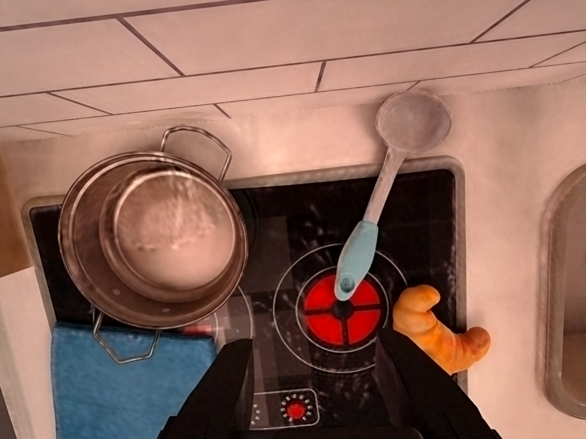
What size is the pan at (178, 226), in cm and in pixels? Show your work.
True size ≈ 9.8 cm
Edges: (124, 152), (195, 322)
Apparent size = √((195 − 124)² + (322 − 152)²) = 184 px
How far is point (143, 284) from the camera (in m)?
0.180
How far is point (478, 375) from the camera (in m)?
0.197
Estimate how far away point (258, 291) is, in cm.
18.3
